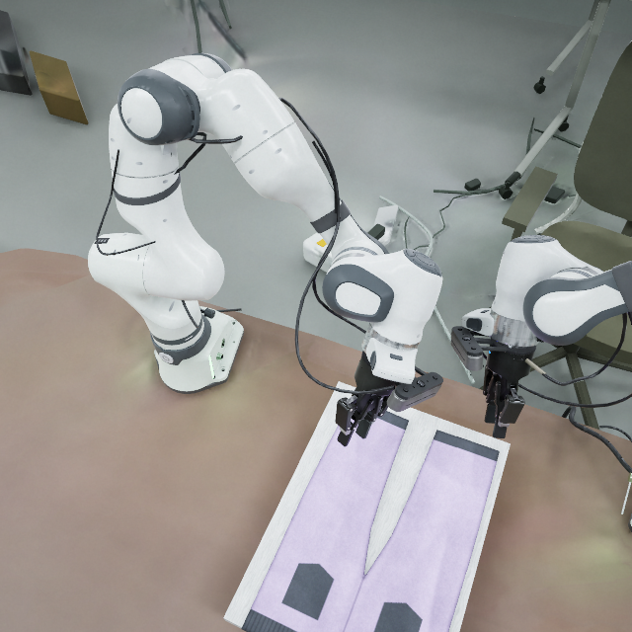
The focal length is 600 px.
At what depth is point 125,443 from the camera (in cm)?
128.8

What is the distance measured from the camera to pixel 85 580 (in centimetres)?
112.2

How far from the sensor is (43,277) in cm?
158.4

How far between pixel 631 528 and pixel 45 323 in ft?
4.481

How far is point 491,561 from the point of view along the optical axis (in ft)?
3.681

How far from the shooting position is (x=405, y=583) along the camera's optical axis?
3.330 feet

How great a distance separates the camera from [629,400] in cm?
212.4

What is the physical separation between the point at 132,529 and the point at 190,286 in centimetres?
49.9

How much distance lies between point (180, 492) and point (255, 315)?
123.4 centimetres

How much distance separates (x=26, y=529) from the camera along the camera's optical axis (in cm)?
118.2

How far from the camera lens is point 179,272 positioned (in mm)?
1055

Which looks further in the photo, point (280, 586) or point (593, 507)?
point (593, 507)

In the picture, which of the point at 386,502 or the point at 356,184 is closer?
the point at 386,502

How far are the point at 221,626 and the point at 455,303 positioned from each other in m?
1.637

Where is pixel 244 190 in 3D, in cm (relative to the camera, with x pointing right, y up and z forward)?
(-33.9, 59.7, 286.0)

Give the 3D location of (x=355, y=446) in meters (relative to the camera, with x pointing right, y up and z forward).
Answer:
(0.076, -0.253, 1.168)

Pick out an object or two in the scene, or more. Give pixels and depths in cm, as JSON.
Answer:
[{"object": "board", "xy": [415, 451], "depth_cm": 116.3}]

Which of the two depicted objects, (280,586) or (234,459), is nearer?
(280,586)
